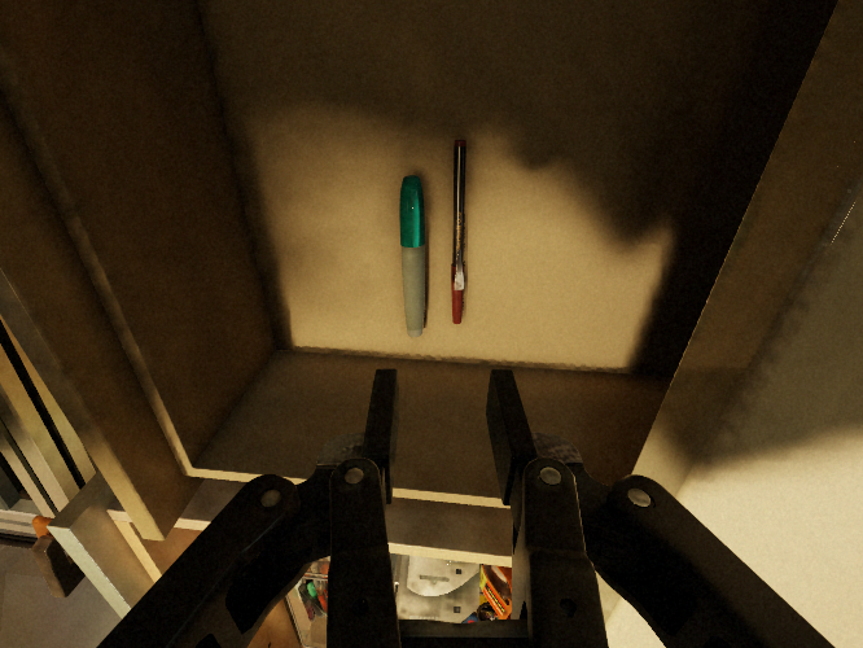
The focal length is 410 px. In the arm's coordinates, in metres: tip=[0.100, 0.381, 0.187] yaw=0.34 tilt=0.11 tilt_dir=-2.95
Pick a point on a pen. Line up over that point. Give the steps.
Pen: at (459, 220)
Spot straight below the gripper: (459, 214)
Error right in the image ~ 0.000 m
Error up in the image ~ -0.005 m
Image right, in the arm's axes = (cos(yaw), sin(yaw)) = (cos(0.34), sin(0.34)) = (0.943, 0.333)
Image up, in the arm's axes = (-sin(yaw), cos(yaw)) = (-0.333, 0.943)
Move = error right * image right + error up * image up = 0.000 * (0.943, 0.333) + (-0.005) * (-0.333, 0.943) = (0.002, -0.005) m
Goal = tip + move = (0.100, 0.381) + (0.002, -0.005) = (0.102, 0.376) m
Distance to move = sqrt(0.002**2 + (-0.005)**2) = 0.005 m
Lined up before the move (within 0.02 m)? 0.005 < 0.02, so yes
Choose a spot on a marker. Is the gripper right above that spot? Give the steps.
Marker: at (415, 232)
Spot straight below the gripper: (459, 214)
Error right in the image ~ -0.033 m
Error up in the image ~ -0.012 m
Image right, in the arm's axes = (cos(yaw), sin(yaw)) = (cos(0.34), sin(0.34)) = (0.943, 0.333)
Image up, in the arm's axes = (-sin(yaw), cos(yaw)) = (-0.333, 0.943)
Move = error right * image right + error up * image up = -0.033 * (0.943, 0.333) + (-0.012) * (-0.333, 0.943) = (-0.027, -0.022) m
Goal = tip + move = (0.100, 0.381) + (-0.027, -0.022) = (0.073, 0.359) m
Distance to move = sqrt((-0.027)**2 + (-0.022)**2) = 0.035 m
Lined up (within 0.02 m)? 0.035 >= 0.02, so no
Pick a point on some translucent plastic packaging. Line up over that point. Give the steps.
Translucent plastic packaging: at (436, 581)
Spot straight below the gripper: (459, 214)
Error right in the image ~ -0.004 m
Error up in the image ~ -0.367 m
Image right, in the arm's axes = (cos(yaw), sin(yaw)) = (cos(0.34), sin(0.34)) = (0.943, 0.333)
Image up, in the arm's axes = (-sin(yaw), cos(yaw)) = (-0.333, 0.943)
Move = error right * image right + error up * image up = -0.004 * (0.943, 0.333) + (-0.367) * (-0.333, 0.943) = (0.118, -0.347) m
Goal = tip + move = (0.100, 0.381) + (0.118, -0.347) = (0.218, 0.034) m
Distance to move = sqrt(0.118**2 + (-0.347)**2) = 0.367 m
Lined up before the move (within 0.02 m)? 0.367 >= 0.02, so no
